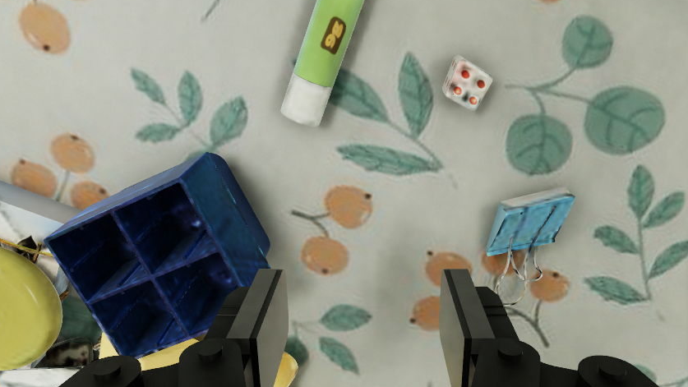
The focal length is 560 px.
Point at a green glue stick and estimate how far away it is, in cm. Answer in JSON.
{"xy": [339, 25], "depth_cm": 22.0}
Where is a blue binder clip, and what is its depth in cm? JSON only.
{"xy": [508, 233], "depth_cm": 26.0}
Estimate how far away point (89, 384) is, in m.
0.103
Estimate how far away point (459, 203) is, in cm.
26.6
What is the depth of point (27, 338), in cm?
25.9
